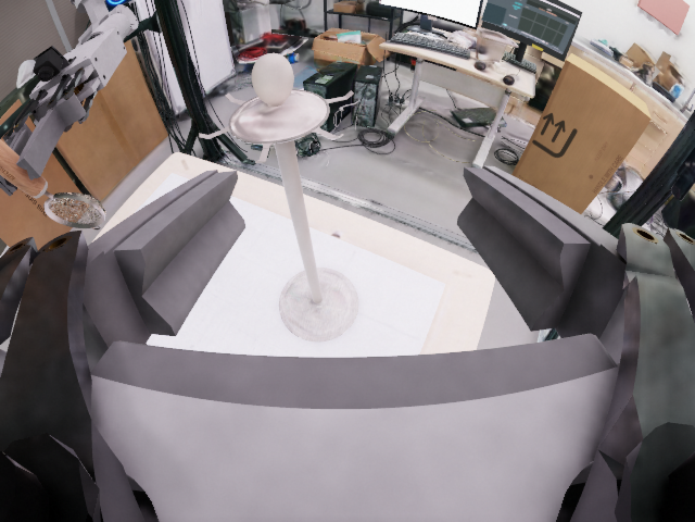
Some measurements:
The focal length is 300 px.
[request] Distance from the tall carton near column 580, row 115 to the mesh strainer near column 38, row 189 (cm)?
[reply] Best guess: 181.4cm.
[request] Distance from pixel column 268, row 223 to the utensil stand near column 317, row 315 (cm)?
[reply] Best guess: 24.9cm.
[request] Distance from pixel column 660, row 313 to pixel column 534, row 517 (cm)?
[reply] Best guess: 2.4cm.
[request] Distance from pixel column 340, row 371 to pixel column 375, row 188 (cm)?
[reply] Best guess: 158.3cm.
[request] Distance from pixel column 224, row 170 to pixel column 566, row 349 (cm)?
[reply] Best guess: 86.2cm.
